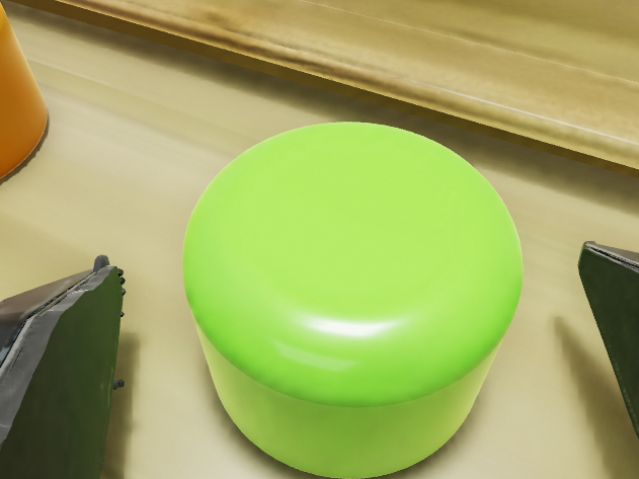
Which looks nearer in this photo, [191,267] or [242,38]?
[191,267]

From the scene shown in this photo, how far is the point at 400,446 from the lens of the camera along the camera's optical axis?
3.57 inches

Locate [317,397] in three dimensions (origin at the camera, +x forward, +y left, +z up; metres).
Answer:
(0.076, 0.000, -0.020)

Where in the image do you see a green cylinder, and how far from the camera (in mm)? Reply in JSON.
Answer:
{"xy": [335, 454], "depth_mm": 91}

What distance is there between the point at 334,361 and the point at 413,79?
0.284 ft

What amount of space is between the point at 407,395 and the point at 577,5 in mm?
133

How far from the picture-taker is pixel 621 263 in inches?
3.66

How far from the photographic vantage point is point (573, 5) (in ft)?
0.532

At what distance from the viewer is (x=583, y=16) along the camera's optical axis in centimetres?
15.9

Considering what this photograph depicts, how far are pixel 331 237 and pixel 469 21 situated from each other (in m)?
0.101

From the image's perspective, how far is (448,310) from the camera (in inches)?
3.05

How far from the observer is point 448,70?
14.2cm

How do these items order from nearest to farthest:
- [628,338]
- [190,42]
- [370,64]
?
[628,338] < [370,64] < [190,42]

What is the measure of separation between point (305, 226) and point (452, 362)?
0.027 metres

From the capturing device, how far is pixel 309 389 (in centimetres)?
7.6

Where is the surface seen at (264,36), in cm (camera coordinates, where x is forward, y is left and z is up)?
(15.2, 1.4, 5.3)

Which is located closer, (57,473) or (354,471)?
(57,473)

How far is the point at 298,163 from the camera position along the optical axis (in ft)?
0.308
